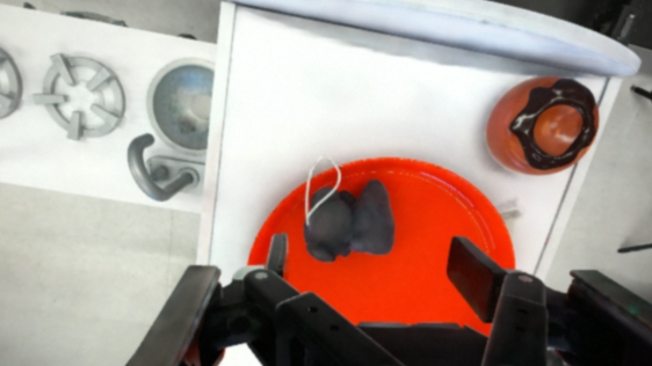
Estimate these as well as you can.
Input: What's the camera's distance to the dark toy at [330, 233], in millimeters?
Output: The dark toy at [330, 233] sits 190 mm from the camera.
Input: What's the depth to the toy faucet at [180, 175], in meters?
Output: Seen from the camera, the toy faucet at [180, 175] lies at a depth of 0.574 m.
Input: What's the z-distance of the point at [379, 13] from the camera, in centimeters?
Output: In this image, the depth of the point at [379, 13] is roughly 17.4 cm.
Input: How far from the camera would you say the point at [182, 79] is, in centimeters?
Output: From the lens, the point at [182, 79] is about 58.2 cm away.
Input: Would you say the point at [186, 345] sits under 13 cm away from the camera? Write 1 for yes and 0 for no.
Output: 1
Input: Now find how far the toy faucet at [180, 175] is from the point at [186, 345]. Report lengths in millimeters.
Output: The real-world distance between the point at [186, 345] and the toy faucet at [180, 175] is approximately 545 mm.
